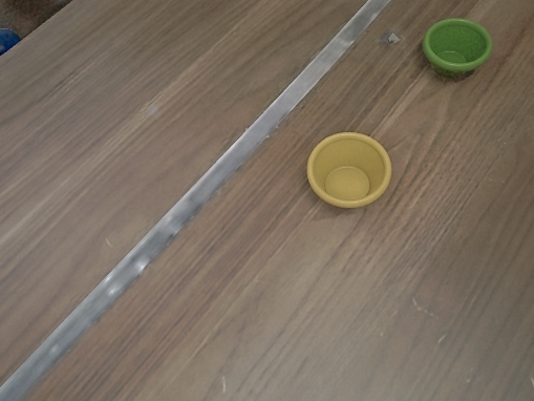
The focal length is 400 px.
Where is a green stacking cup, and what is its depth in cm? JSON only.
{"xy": [471, 50], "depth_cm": 32.1}
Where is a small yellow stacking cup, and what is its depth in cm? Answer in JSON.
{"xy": [334, 160], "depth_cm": 29.2}
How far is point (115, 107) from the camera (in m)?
0.350
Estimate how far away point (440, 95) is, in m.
0.319
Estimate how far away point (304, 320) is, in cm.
25.9
